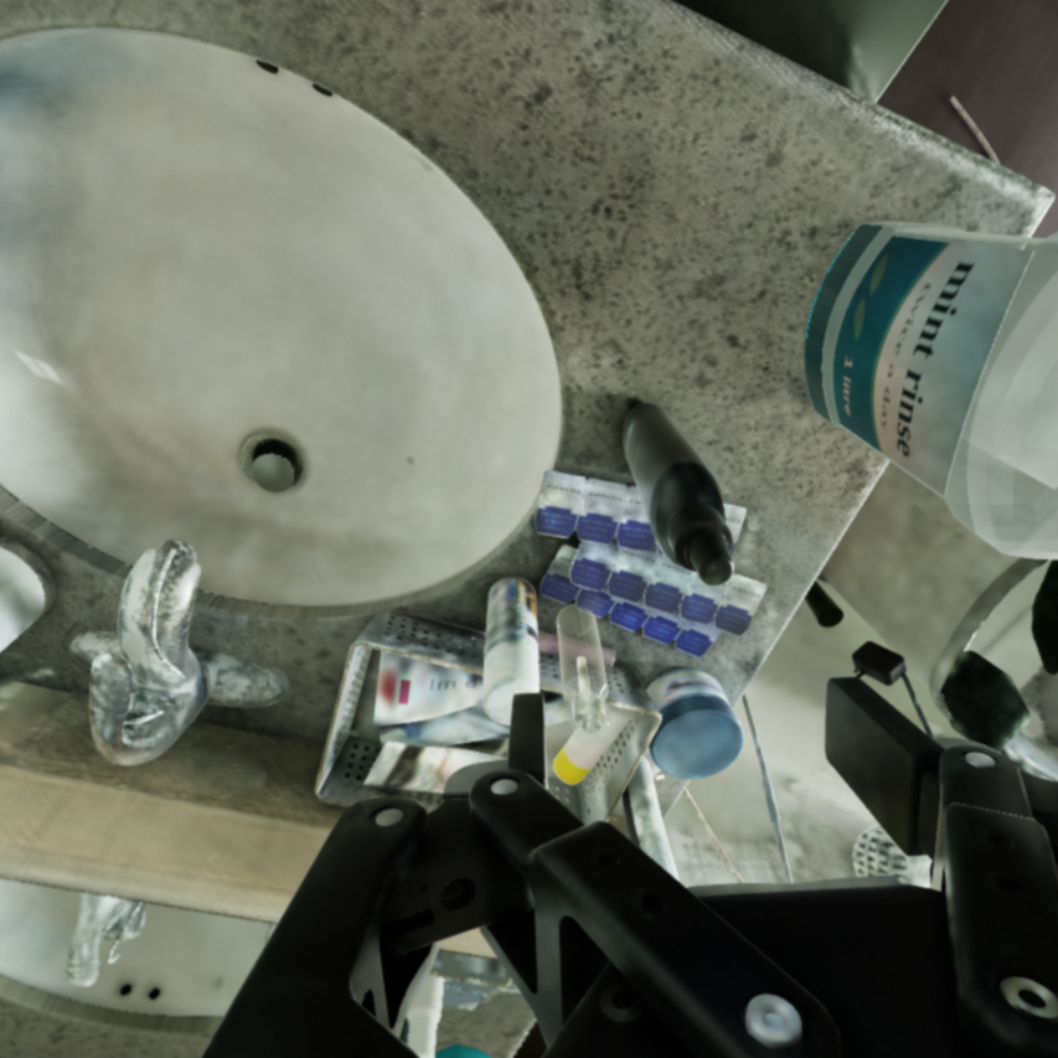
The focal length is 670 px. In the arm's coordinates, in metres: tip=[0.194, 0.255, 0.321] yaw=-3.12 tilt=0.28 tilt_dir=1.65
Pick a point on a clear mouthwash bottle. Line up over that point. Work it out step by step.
Clear mouthwash bottle: at (986, 393)
Spot straight below the gripper: (575, 394)
Error right in the image ≈ 0.143 m
Error up in the image ≈ 0.044 m
Image right, in the arm's axes = (cos(yaw), sin(yaw)) = (cos(-3.12), sin(-3.12)) = (-1.000, -0.022)
Image up, in the arm's axes = (-sin(yaw), cos(yaw)) = (0.022, -1.000)
Move = error right · image right + error up · image up = 0.143 · (-1.000, -0.022) + 0.044 · (0.022, -1.000) = (-0.142, -0.047) m
New position = tip + move = (0.194, 0.255) + (-0.142, -0.047) = (0.052, 0.208) m
Distance to move = √((-0.142)² + (-0.047)²) = 0.150 m
Already lined up (within 0.02 m)? 0.150 ≥ 0.02, so no
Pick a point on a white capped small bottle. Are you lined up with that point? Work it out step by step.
White capped small bottle: at (521, 618)
Spot straight below the gripper: (575, 394)
Error right in the image ≈ -0.043 m
Error up in the image ≈ -0.133 m
Image right, in the arm's axes = (cos(yaw), sin(yaw)) = (cos(-3.12), sin(-3.12)) = (-1.000, -0.022)
Image up, in the arm's axes = (-sin(yaw), cos(yaw)) = (0.022, -1.000)
Move = error right · image right + error up · image up = -0.043 · (-1.000, -0.022) + (-0.133) · (0.022, -1.000) = (0.040, 0.134) m
New position = tip + move = (0.194, 0.255) + (0.040, 0.134) = (0.234, 0.389) m
Distance to move = √(0.040² + 0.134²) = 0.140 m
Lined up (within 0.02 m)? 0.140 ≥ 0.02, so no
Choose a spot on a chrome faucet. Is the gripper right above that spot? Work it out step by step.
Chrome faucet: at (143, 624)
Spot straight below the gripper: (575, 394)
Error right in the image ≈ -0.269 m
Error up in the image ≈ -0.108 m
Image right, in the arm's axes = (cos(yaw), sin(yaw)) = (cos(-3.12), sin(-3.12)) = (-1.000, -0.022)
Image up, in the arm's axes = (-sin(yaw), cos(yaw)) = (0.022, -1.000)
Move = error right · image right + error up · image up = -0.269 · (-1.000, -0.022) + (-0.108) · (0.022, -1.000) = (0.267, 0.114) m
New position = tip + move = (0.194, 0.255) + (0.267, 0.114) = (0.461, 0.369) m
Distance to move = √(0.267² + 0.114²) = 0.290 m
Lined up (within 0.02 m)? 0.290 ≥ 0.02, so no
